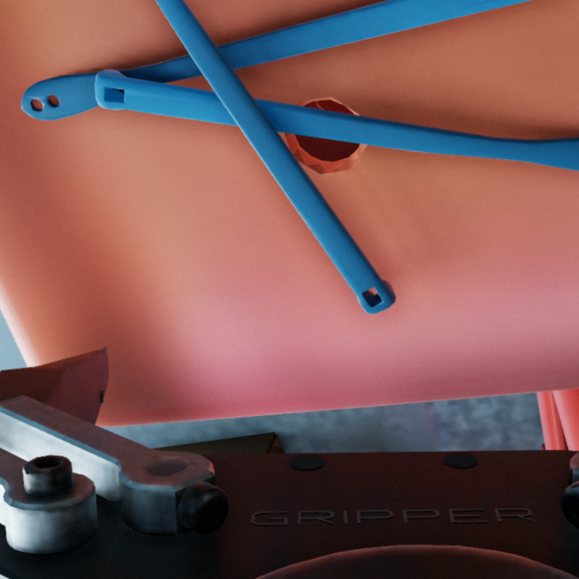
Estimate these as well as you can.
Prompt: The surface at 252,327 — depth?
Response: The camera is 12.1 inches from the surface at 252,327.

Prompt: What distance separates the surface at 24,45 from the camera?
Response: 10.8 inches from the camera.

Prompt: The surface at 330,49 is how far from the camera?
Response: Around 10.2 inches.

